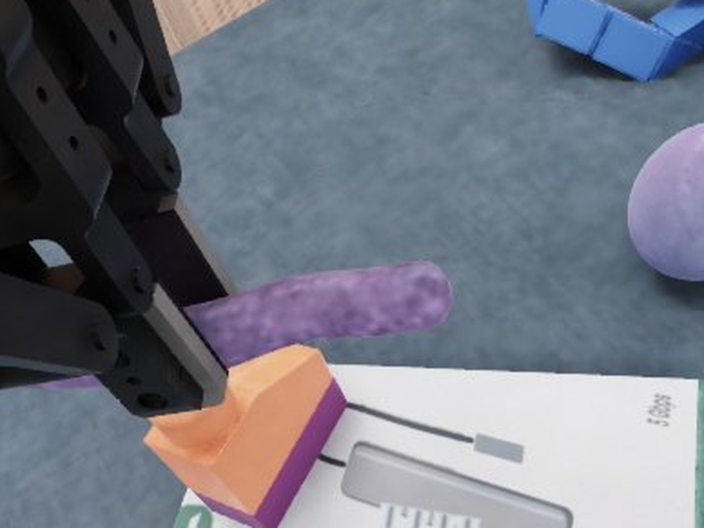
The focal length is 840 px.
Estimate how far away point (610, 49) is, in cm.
43.7
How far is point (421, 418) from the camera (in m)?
0.330
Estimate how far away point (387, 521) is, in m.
0.307
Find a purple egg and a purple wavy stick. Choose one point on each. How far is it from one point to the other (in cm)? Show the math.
Purple egg: pixel (683, 209), depth ≈ 31.8 cm
Purple wavy stick: pixel (231, 331), depth ≈ 18.5 cm
Offset in the image plane ≈ 16.1 cm
Depth offset = 31.8 − 18.5 = 13.3 cm
Distance = √(offset in the image plane² + depth offset²) = √(16.1² + 13.3²) = 20.9 cm
